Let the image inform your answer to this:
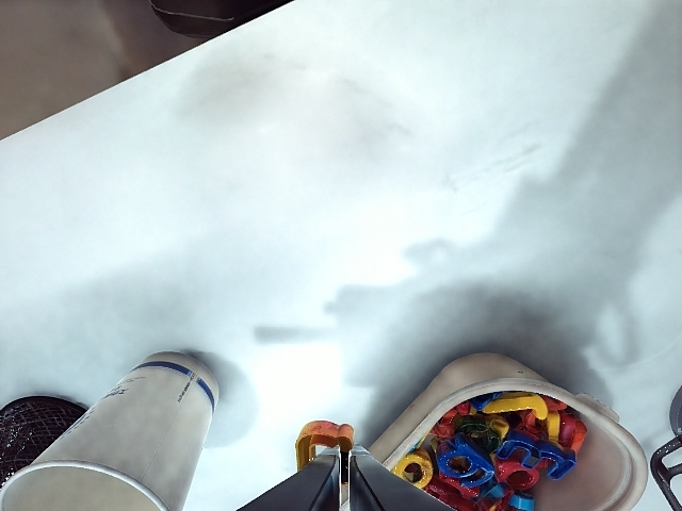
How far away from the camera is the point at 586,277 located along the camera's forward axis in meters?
0.204

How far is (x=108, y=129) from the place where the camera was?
19.0 cm

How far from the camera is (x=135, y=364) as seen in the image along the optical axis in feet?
0.788

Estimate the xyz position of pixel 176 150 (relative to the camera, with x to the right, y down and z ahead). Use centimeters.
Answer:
(-7.8, -5.0, 19.2)

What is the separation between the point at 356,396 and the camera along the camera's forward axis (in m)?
0.240

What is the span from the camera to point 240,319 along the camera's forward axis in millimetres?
225

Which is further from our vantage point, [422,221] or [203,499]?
[203,499]

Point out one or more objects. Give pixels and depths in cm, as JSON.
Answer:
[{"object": "blue letter", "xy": [532, 447], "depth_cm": 21.6}, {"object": "green letter", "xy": [472, 422], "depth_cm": 20.6}, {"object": "grey mug", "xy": [667, 473], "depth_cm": 22.7}]

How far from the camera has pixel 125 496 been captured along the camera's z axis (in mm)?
210

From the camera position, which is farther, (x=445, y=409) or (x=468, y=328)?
(x=468, y=328)

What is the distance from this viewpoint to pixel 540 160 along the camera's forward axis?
18.4 cm

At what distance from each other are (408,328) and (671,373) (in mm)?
146

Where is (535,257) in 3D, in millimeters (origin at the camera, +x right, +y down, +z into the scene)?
(97, 1, 201)

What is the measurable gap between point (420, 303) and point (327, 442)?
0.303 ft

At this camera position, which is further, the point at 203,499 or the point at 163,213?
the point at 203,499

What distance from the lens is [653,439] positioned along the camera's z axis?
0.783ft

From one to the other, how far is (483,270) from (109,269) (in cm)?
19.8

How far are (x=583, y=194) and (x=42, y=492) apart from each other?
0.285 m
